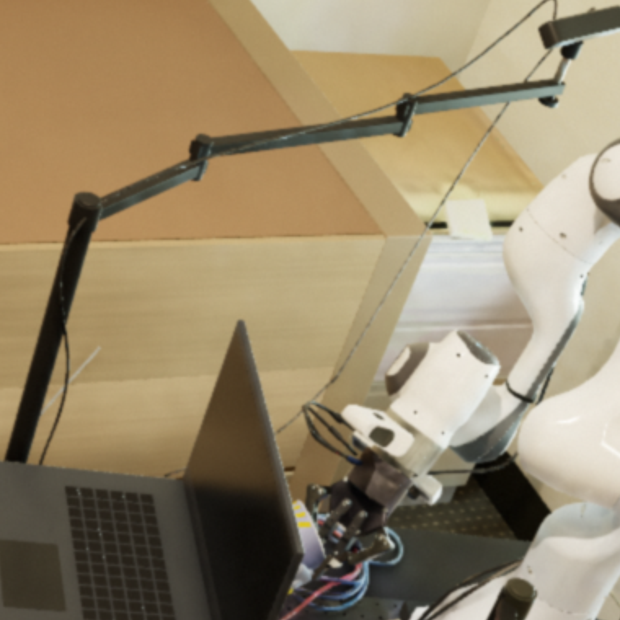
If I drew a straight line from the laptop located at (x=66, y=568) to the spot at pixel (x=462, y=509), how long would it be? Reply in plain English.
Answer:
Measured point to point, the laptop located at (x=66, y=568) and the spot at pixel (x=462, y=509) are 1.85 m apart.
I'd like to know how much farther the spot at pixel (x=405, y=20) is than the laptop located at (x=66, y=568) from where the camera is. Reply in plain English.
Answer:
The offset in depth of the spot at pixel (x=405, y=20) relative to the laptop located at (x=66, y=568) is 1.68 m.
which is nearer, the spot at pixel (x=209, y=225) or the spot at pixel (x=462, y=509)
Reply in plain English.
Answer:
When the spot at pixel (x=209, y=225) and the spot at pixel (x=462, y=509) are compared by distance to the camera, the closer is the spot at pixel (x=209, y=225).
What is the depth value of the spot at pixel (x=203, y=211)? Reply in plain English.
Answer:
Looking through the camera, the spot at pixel (x=203, y=211) is about 3.10 m away.
